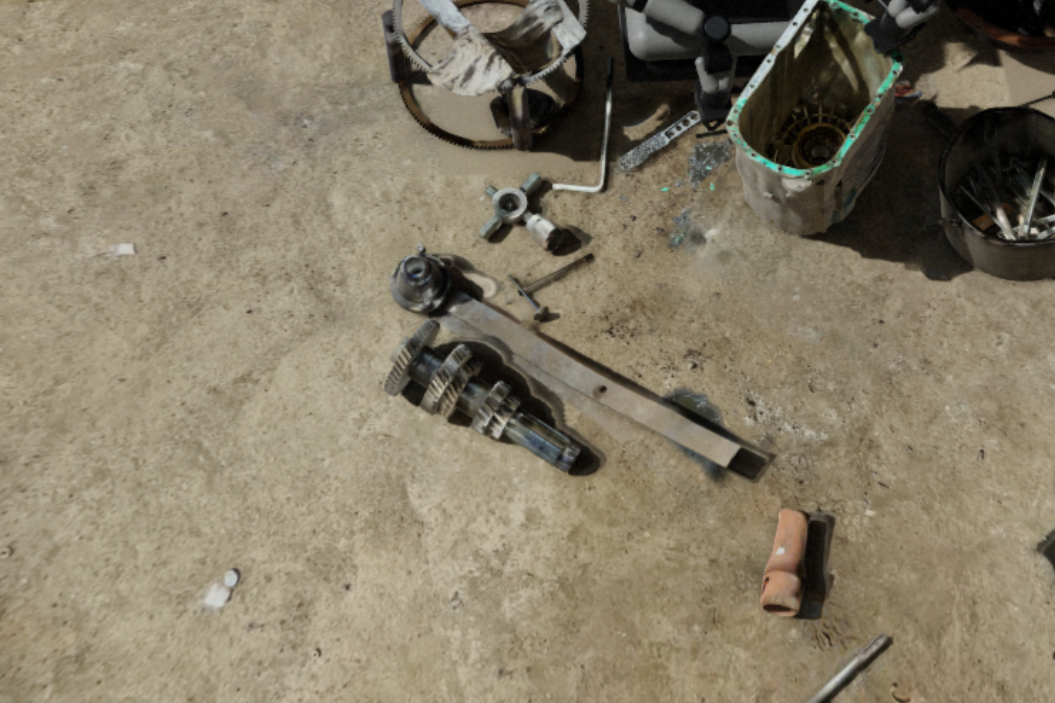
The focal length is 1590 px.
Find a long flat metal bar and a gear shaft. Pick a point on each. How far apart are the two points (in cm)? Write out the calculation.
Long flat metal bar: at (517, 335), depth ≈ 326.9 cm
Gear shaft: at (506, 411), depth ≈ 311.0 cm
Gap in the image plane ≈ 14.5 cm
Depth gap = 326.9 - 311.0 = 15.9 cm
Distance = √(gap in the image plane² + depth gap²) = √(14.5² + 15.9²) = 21.5 cm
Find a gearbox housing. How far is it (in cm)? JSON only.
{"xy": [803, 113], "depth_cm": 341.5}
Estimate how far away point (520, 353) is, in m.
3.252
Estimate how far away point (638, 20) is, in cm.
339.6
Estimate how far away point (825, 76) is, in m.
3.365
